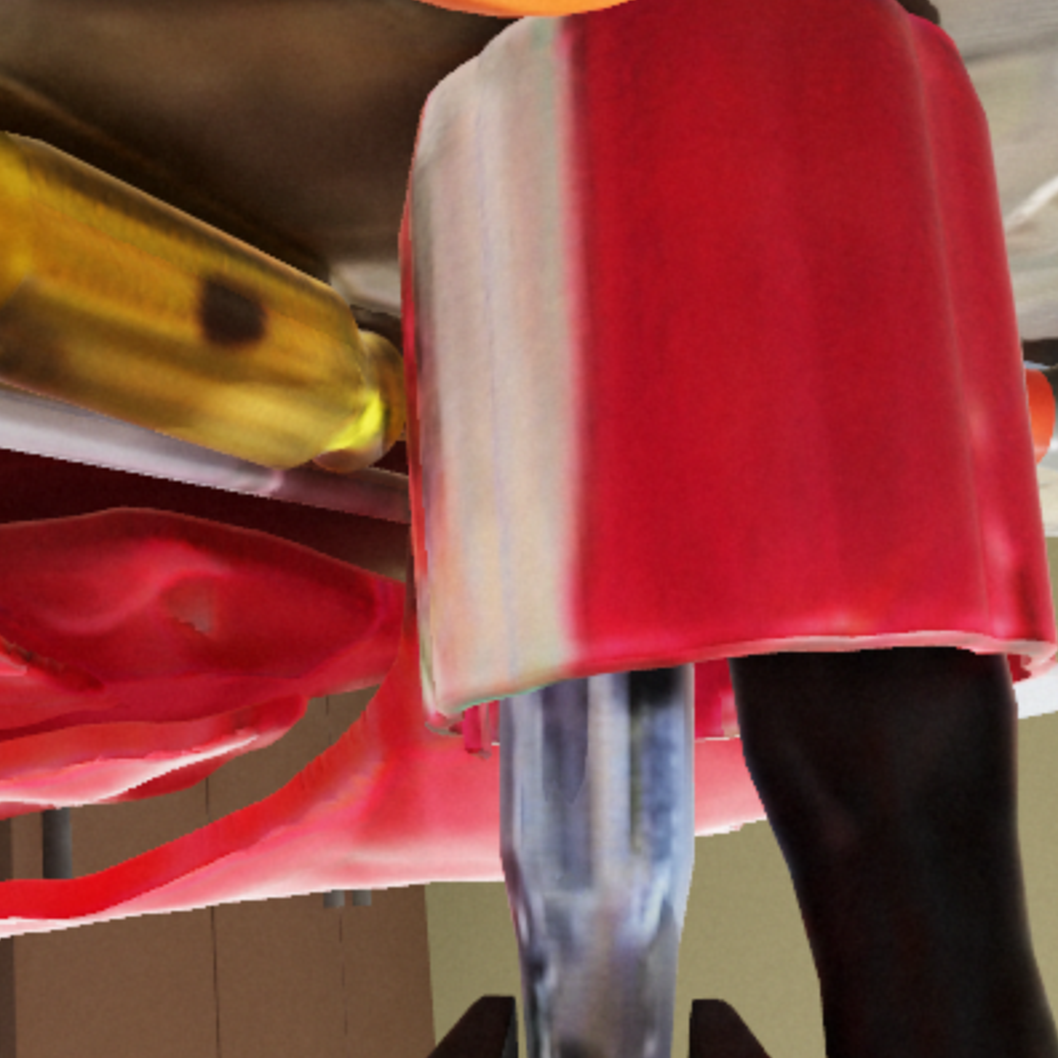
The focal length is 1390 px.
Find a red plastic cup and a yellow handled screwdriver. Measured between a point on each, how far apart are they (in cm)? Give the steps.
Red plastic cup: at (607, 388), depth ~ 9.2 cm
Yellow handled screwdriver: at (28, 233), depth ~ 10.1 cm
Gap in the image plane ~ 4.4 cm
Depth gap = 10.1 - 9.2 = 0.9 cm
Distance = sqrt(gap in the image plane**2 + depth gap**2) = sqrt(4.4**2 + 0.9**2) = 4.5 cm
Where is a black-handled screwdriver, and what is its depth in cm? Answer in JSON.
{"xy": [915, 738], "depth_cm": 9.4}
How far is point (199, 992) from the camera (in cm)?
151.1
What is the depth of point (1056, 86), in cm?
11.9
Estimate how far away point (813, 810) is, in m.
0.10
